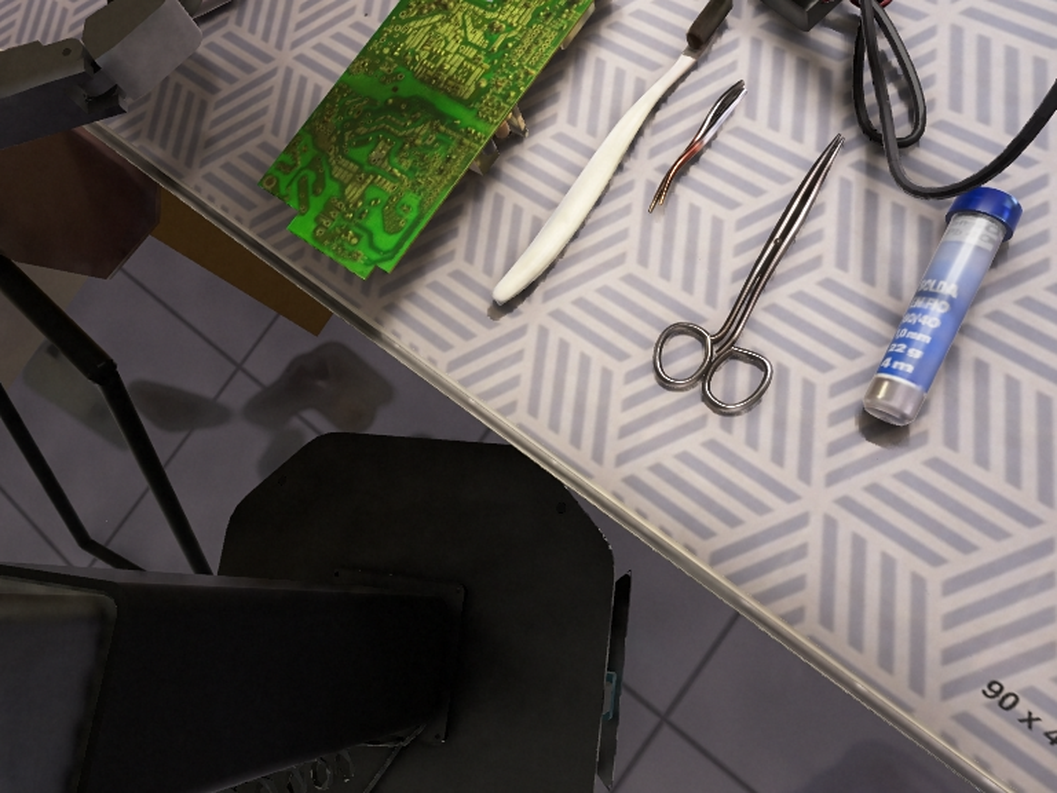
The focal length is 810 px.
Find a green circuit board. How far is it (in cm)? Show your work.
Pixel: (417, 145)
Endpoints: (360, 52), (496, 158)
Size in the image = √((496 − 360)² + (158 − 52)²) = 172 px
True size ≈ 9.3 cm
Depth = focal length × true size ÷ size in the image = 810 × 9.3 ÷ 172 = 43.8 cm
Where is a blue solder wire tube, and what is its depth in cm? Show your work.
Pixel: (948, 296)
Endpoints: (883, 419), (984, 214)
Size in the image = √((984 − 883)² + (419 − 214)²) = 229 px
True size ≈ 9.7 cm
Depth = focal length × true size ÷ size in the image = 810 × 9.7 ÷ 229 = 34.3 cm
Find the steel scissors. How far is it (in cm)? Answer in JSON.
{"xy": [779, 234], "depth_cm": 38.6}
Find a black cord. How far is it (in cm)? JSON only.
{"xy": [887, 25], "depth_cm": 38.4}
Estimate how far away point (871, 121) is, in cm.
39.2
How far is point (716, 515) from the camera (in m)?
0.37
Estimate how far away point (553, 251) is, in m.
0.41
